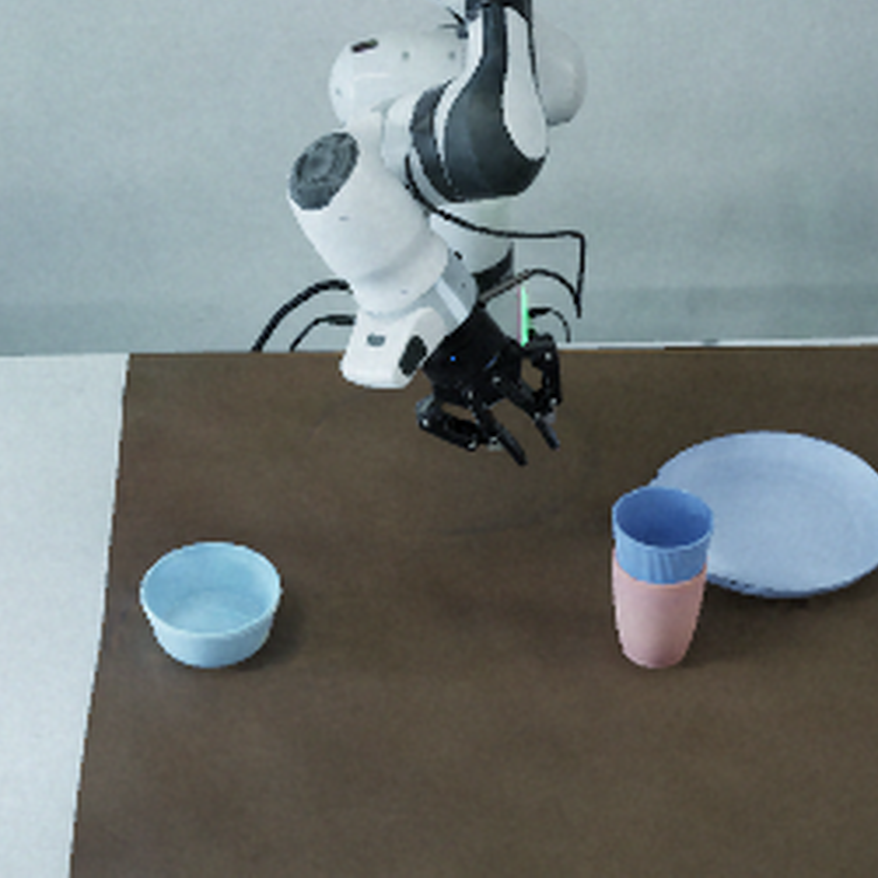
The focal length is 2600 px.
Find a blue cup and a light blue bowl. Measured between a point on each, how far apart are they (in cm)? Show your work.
Blue cup: pixel (666, 529), depth ≈ 219.5 cm
Light blue bowl: pixel (232, 620), depth ≈ 226.7 cm
Gap in the image plane ≈ 37.7 cm
Depth gap = 226.7 - 219.5 = 7.2 cm
Total distance = sqrt(gap in the image plane^2 + depth gap^2) = sqrt(37.7^2 + 7.2^2) = 38.4 cm
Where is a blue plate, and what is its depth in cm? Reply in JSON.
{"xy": [809, 543], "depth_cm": 231.6}
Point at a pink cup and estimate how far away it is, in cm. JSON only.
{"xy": [659, 631], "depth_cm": 216.8}
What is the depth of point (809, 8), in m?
3.055
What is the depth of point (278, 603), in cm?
222.2
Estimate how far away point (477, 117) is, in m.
2.050
